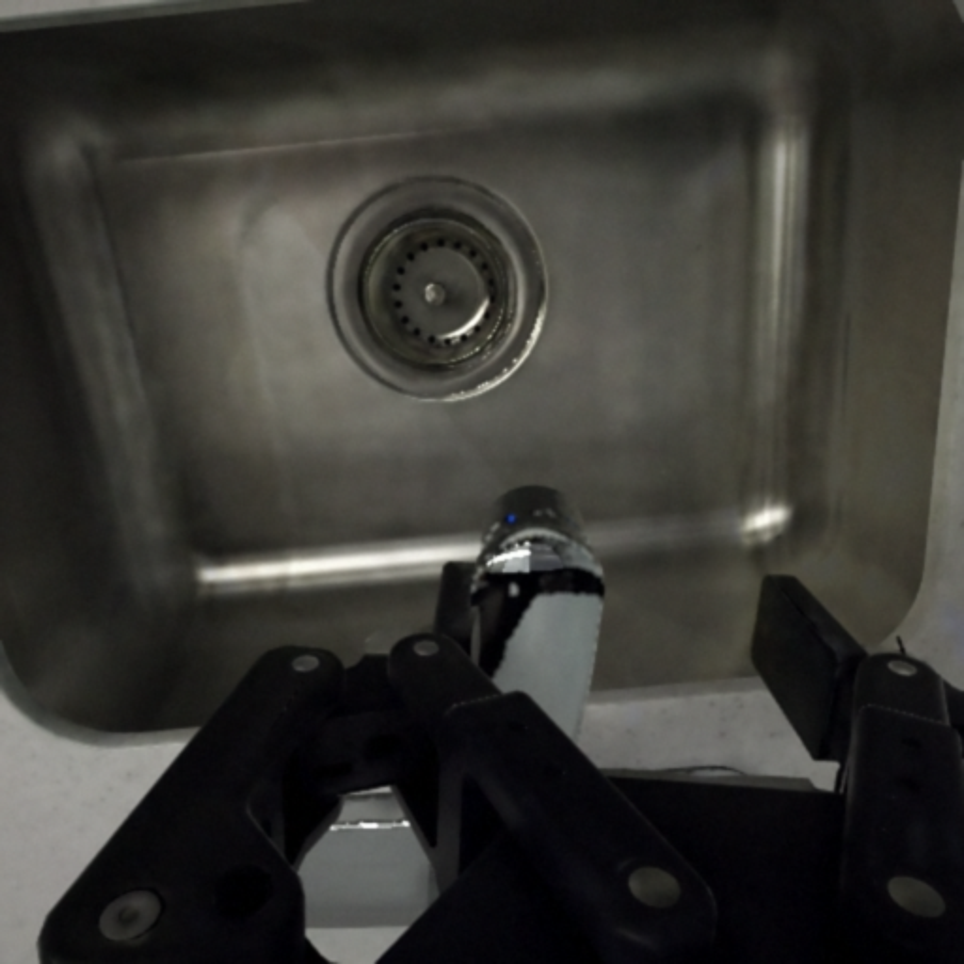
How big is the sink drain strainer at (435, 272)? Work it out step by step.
True size ≈ 8.0 cm
Edges: (435, 216), (435, 367)
Size in pixels = 367 − 216 = 151 px
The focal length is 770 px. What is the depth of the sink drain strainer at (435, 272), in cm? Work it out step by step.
Distance from the camera = focal length × true size / size in pixels = 770 × 8.0 / 151 = 40.8 cm
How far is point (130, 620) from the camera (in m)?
0.423
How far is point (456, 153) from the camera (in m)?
0.393
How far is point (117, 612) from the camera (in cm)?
41.9
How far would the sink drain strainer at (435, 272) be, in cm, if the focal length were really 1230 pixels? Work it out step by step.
Distance from the camera = focal length × true size / size in pixels = 1230 × 8.0 / 151 = 65.2 cm
